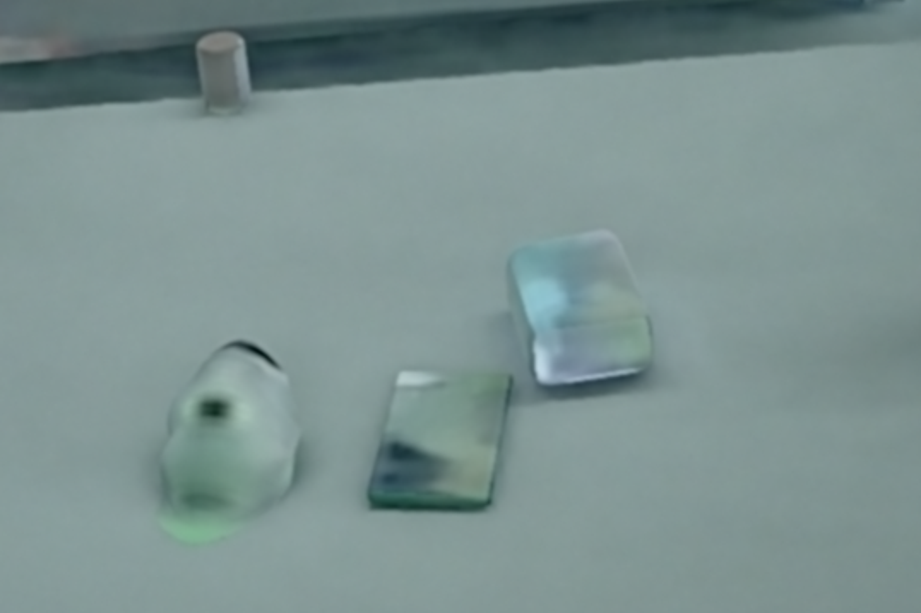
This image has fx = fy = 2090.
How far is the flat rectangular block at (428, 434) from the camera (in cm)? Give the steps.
True size ≈ 6.6 cm
Edges: (383, 426), (501, 449)
Apparent size = √((501 - 383)² + (449 - 426)²) = 120 px
Depth = focal length · true size / apparent size = 2090 · 6.6 / 120 = 115.0 cm
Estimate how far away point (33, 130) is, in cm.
149.5
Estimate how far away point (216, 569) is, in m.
1.057
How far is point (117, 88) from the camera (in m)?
1.533
